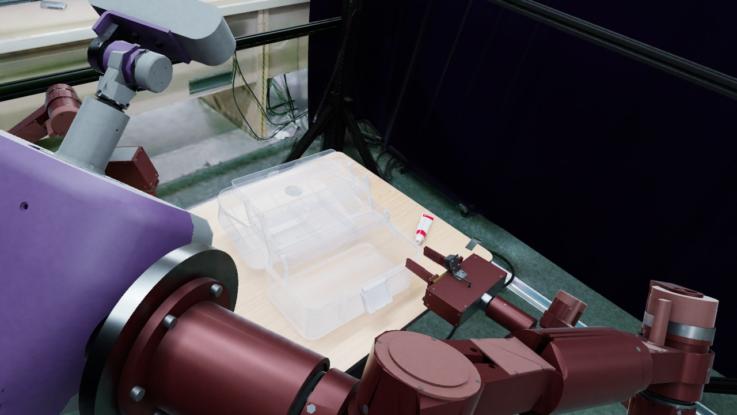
(1) depth from camera for the clear plastic organizer box at (319, 214)
Report lengths in m. Reply in plain English.
Solution: The z-distance from the camera to the clear plastic organizer box at (319, 214) is 1.22m.
(2) Between the spot at (218, 371) and the spot at (500, 56), what's closest to the camera? Reply in plain English.
Solution: Measured from the camera, the closer of the spot at (218, 371) and the spot at (500, 56) is the spot at (218, 371).
(3) Where along the depth axis is the spot at (728, 157), counting from the camera, in m? Reply in plain English.
Solution: The distance between the lens and the spot at (728, 157) is 1.70m.
(4) If you stretched a string from the spot at (218, 371) straight to the clear plastic organizer box at (319, 214), how long would it be, in m? Reply in plain English.
Solution: The vector from the spot at (218, 371) to the clear plastic organizer box at (319, 214) has a length of 0.83m.
(5) How much deeper does the spot at (537, 108) sit in the image than the spot at (129, 59), in m? Reply in plain English.
Solution: The depth gap between the spot at (129, 59) and the farther spot at (537, 108) is 1.64m.
(6) How far is the spot at (200, 56) from me, looking through this camera, in m? Reply in plain English.
Solution: Relative to the camera, the spot at (200, 56) sits at a depth of 0.53m.
(7) How far from the camera would you say the spot at (710, 391) is, in m? Reply in plain English.
Solution: Judging by eye, the spot at (710, 391) is 1.74m from the camera.
(8) Any idea how far the spot at (200, 56) is from the spot at (129, 59), in m? Reply in plain English.
Solution: Taking depth into account, the spot at (200, 56) and the spot at (129, 59) are 0.06m apart.
